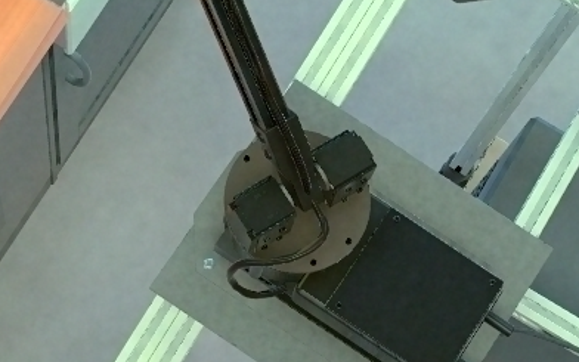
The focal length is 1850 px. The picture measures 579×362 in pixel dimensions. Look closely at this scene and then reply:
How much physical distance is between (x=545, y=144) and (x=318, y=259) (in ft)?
1.260

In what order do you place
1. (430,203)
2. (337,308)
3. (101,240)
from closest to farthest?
(337,308), (430,203), (101,240)

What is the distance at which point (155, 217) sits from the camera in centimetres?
195.0

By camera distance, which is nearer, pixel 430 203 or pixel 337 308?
pixel 337 308

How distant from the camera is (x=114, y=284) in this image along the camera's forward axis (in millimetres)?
1927

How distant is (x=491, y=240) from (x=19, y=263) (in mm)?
719

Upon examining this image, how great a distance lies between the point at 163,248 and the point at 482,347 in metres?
0.676

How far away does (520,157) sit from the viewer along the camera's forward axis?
5.087 feet

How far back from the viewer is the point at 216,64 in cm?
200.0

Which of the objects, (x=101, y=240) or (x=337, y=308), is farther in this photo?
(x=101, y=240)

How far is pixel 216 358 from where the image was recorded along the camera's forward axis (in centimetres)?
191.8

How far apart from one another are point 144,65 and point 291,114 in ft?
2.749

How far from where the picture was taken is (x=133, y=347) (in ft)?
4.288

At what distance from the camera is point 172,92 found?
1.987m

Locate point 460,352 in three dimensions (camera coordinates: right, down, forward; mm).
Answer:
(117, 117, 1267)

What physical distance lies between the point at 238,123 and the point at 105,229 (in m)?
0.184

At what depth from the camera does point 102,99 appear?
6.283 feet

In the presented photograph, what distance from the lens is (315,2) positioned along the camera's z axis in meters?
2.030

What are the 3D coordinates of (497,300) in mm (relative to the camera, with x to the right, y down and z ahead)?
(147, 85, 1314)

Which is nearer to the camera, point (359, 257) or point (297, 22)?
point (359, 257)

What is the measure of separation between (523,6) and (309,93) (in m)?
0.747

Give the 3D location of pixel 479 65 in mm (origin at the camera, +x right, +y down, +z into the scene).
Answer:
(208, -126, 2031)

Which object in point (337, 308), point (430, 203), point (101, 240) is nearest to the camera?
point (337, 308)
